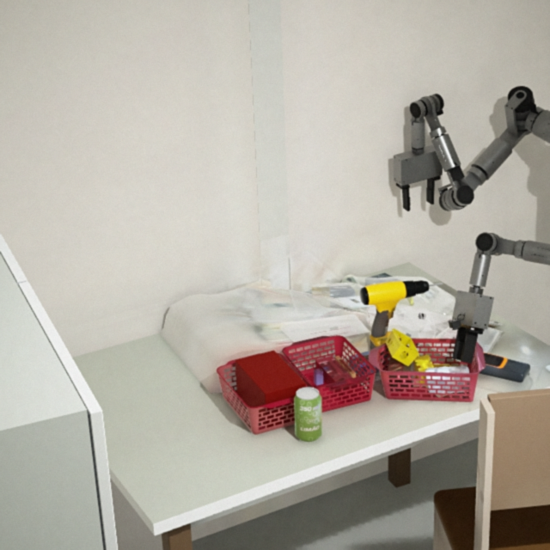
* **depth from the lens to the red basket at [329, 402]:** 3.25 m
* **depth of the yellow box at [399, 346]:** 3.25 m
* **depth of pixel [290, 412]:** 3.14 m
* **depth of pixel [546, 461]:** 2.87 m
